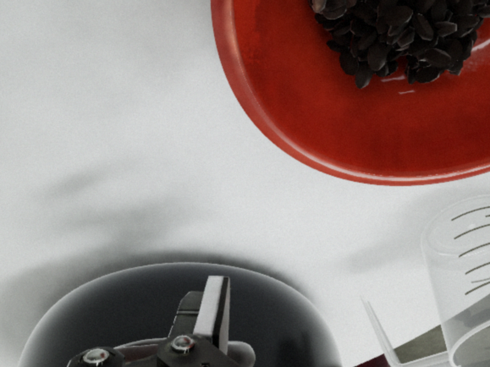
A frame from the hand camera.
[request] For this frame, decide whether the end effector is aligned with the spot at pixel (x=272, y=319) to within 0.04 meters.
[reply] No.
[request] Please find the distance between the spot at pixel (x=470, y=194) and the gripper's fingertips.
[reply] Roughly 16.8 centimeters.
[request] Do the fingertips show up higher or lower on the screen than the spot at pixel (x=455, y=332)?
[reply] The fingertips are higher in the photo.
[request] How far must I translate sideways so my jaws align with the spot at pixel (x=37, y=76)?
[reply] About 13.4 centimeters left.
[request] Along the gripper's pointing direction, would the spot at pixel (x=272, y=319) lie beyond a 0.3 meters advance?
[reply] No.
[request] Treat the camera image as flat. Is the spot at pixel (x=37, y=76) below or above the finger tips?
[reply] In the camera image, the spot at pixel (x=37, y=76) is above the finger tips.
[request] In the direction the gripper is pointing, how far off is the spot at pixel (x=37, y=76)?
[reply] It's 7.2 centimeters.
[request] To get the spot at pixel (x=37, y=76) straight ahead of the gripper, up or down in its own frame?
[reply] Move up.
